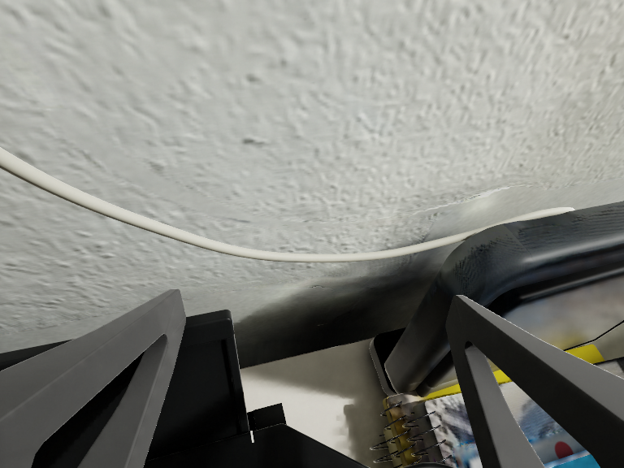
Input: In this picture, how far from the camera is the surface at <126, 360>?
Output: 8.3 cm
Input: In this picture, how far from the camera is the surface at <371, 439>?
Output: 28.0 cm
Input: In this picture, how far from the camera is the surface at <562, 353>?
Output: 7.4 cm
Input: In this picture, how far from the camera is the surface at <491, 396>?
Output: 9.6 cm
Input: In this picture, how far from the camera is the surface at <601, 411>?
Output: 5.7 cm
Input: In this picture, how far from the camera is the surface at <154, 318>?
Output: 9.6 cm
